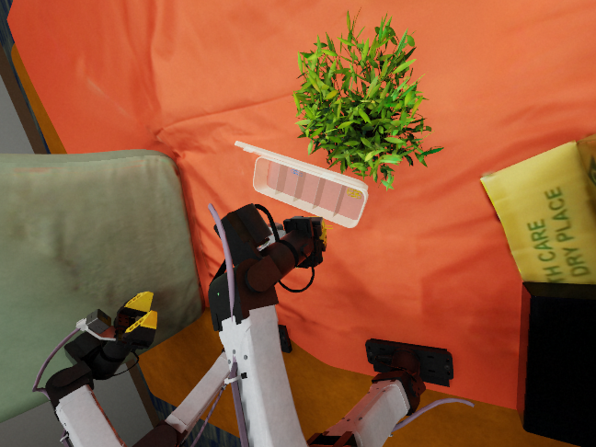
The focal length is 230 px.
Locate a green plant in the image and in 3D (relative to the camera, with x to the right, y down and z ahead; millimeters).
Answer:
[361, 124], at (98, -146, 350)

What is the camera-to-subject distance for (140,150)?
0.718 metres

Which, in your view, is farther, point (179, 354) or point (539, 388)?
point (179, 354)

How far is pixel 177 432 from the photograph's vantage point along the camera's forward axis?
483mm

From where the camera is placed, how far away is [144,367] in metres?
1.442

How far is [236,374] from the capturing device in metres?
0.254

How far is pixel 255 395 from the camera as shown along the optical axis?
0.235 metres

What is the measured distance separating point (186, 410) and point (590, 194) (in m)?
0.880

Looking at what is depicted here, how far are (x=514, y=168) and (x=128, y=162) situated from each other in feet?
2.872

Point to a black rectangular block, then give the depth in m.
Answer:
(561, 385), 0.362 m

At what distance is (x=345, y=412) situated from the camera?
71.8 centimetres

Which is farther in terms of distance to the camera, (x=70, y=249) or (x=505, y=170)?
(x=70, y=249)

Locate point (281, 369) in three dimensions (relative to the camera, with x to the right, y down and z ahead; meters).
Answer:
(-0.017, 0.174, 0.267)

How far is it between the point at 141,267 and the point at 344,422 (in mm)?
676

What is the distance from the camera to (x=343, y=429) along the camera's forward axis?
307mm

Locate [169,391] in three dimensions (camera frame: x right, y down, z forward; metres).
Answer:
(-0.744, 0.995, 1.359)

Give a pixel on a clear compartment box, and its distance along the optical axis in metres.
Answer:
(282,185), 0.610 metres

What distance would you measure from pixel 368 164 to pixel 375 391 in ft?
1.321

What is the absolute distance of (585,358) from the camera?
0.339 m
